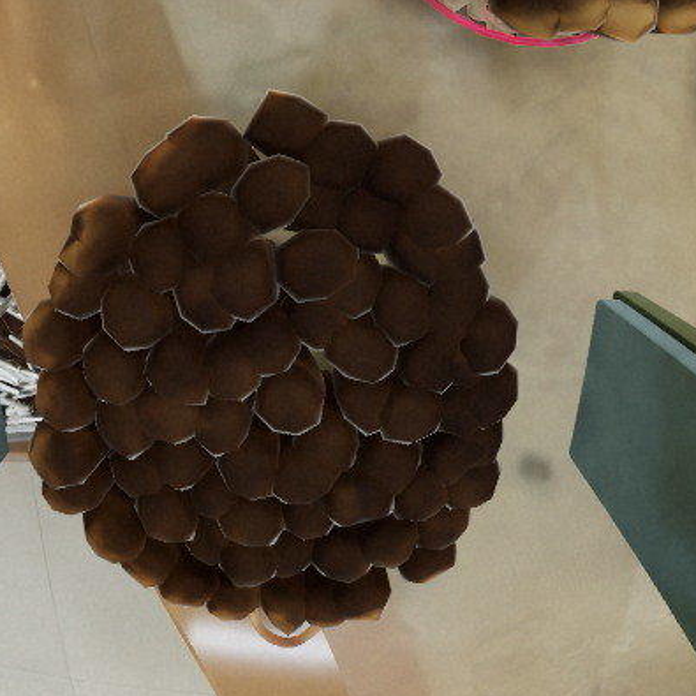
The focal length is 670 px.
- depth of point <178, 524>: 3.1 in
- point <467, 125> camera range: 4.8 in
- camera-to-point <288, 520> distance: 3.2 in
- point <178, 524> → point <298, 510> length: 0.6 in
